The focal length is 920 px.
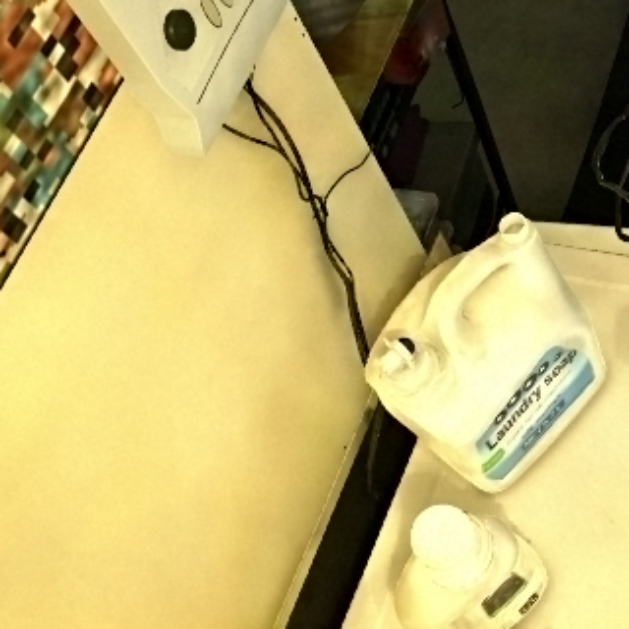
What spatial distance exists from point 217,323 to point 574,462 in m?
0.427

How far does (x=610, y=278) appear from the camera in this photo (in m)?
1.099

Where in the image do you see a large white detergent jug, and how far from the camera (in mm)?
(455, 356), 898 mm

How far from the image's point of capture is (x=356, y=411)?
1176 mm

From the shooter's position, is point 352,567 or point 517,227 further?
point 352,567

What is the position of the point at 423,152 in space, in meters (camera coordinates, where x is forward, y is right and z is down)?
(2.053, 0.243, -0.357)

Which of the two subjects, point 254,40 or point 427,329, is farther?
point 427,329

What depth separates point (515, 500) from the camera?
101.0 centimetres

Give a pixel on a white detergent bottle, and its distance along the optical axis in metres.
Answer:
(514, 578), 0.861 metres

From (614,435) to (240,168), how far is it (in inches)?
19.64

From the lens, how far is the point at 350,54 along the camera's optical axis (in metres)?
1.584

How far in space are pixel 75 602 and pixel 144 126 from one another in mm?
412

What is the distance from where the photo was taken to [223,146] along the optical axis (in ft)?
2.873

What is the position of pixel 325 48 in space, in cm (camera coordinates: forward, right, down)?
(161.7, 2.1, -45.5)

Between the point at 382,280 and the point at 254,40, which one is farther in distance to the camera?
the point at 382,280

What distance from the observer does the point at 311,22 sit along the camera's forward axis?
150.2 centimetres

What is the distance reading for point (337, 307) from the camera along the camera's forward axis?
109.4 cm

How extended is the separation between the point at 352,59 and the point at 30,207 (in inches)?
39.07

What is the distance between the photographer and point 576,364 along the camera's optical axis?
38.10 inches
